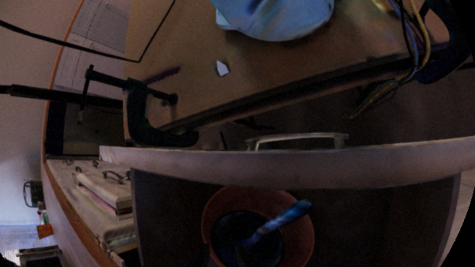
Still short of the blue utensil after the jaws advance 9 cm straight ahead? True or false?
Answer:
false
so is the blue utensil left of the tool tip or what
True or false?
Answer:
false
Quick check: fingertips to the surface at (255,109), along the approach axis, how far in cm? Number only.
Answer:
10.8
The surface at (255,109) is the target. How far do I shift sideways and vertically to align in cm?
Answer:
right by 4.0, then up by 11.3
